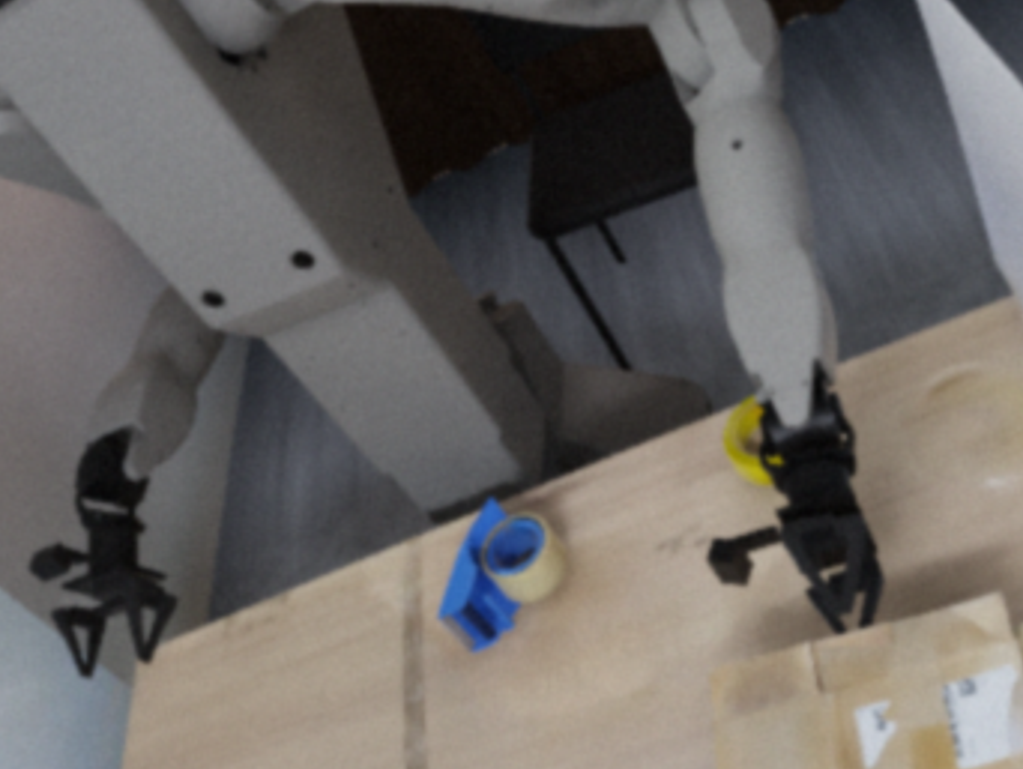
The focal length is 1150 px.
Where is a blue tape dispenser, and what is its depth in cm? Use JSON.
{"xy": [477, 596], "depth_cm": 123.1}
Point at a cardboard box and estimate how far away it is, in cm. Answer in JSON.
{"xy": [839, 737], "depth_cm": 87.4}
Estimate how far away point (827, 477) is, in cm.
95.3
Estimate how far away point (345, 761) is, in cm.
120.6
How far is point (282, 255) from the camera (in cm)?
111.5
